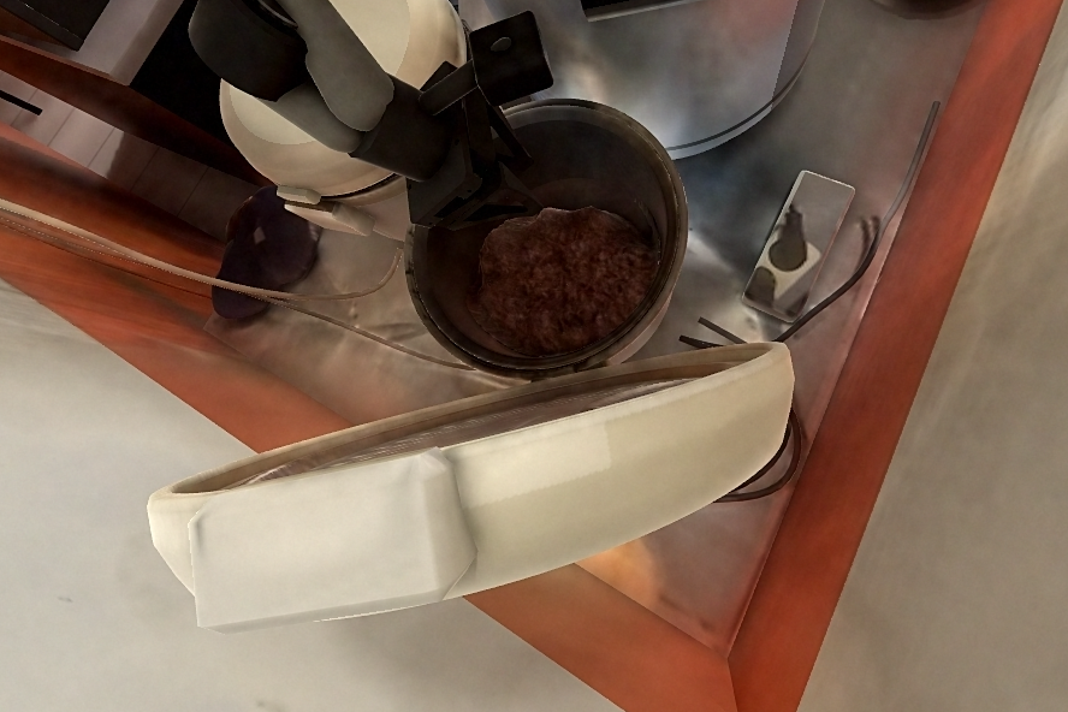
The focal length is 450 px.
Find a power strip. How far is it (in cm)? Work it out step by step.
Pixel: (810, 225)
Edge pixels: (767, 313), (828, 178)
Apparent size = √((828 - 767)² + (313 - 178)²) = 148 px
True size ≈ 17.0 cm
Depth = focal length × true size / apparent size = 450 × 17.0 / 148 = 51.7 cm
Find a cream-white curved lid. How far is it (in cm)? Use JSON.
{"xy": [444, 481], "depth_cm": 9.1}
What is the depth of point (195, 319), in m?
0.694
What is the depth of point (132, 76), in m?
0.812
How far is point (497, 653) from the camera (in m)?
0.313
